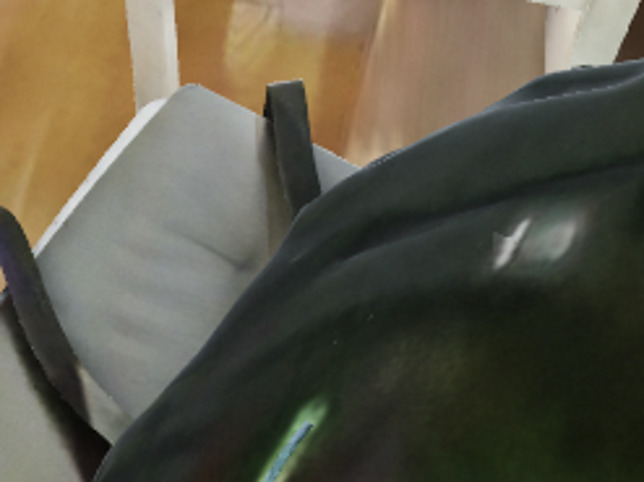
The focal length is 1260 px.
### What is the depth value of point 327,256 in inches? Just the number.
22.9

### Find the distance between point 9,420 and point 499,29. Measure in inches. Just the number.
39.1

### Length of the straight line joining point 509,267 and point 454,389 in inches? Just the number.
2.1

### From the camera's point of view, is point 457,48 or point 142,423 farther away?
point 457,48

### whether point 9,420 is farther from the viewer than point 509,267
(yes/no)
Yes.

